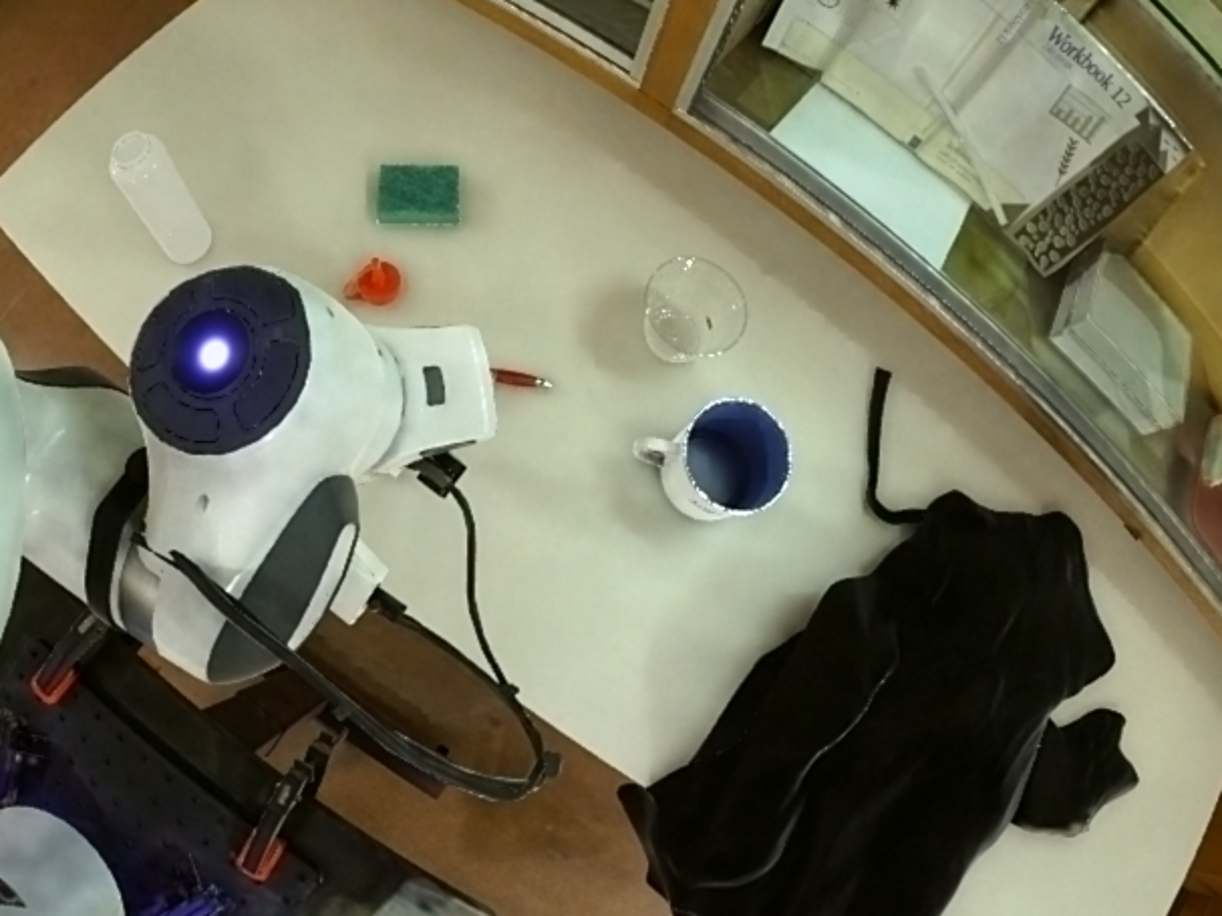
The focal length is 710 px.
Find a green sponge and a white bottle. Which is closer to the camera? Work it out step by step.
Green sponge: pixel (421, 196), depth: about 67.0 cm
White bottle: pixel (149, 188), depth: about 51.1 cm
Depths: 51.1 < 67.0
Closer: white bottle
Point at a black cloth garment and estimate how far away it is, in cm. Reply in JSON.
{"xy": [794, 812], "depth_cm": 52.8}
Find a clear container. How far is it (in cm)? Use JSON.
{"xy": [705, 304], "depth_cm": 67.1}
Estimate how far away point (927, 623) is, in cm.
61.3
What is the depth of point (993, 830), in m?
0.55
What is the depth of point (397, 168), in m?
0.68
